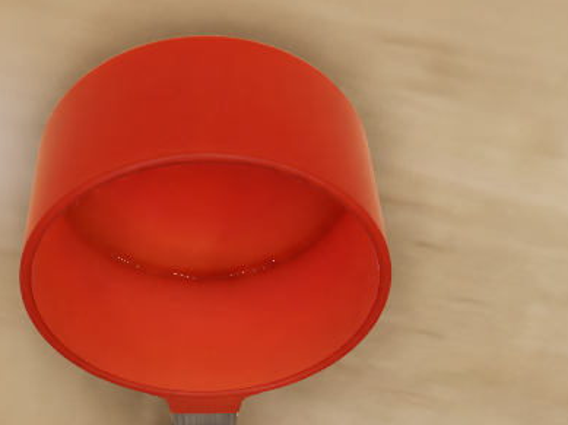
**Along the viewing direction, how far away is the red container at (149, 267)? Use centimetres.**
About 21.1 centimetres

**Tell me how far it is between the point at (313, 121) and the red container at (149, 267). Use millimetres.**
About 62 millimetres

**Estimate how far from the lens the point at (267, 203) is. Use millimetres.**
About 201 millimetres

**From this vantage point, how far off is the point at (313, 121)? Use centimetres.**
About 16.5 centimetres

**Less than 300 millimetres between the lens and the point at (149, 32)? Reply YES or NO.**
YES

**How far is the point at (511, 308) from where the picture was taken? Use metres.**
About 0.226 metres

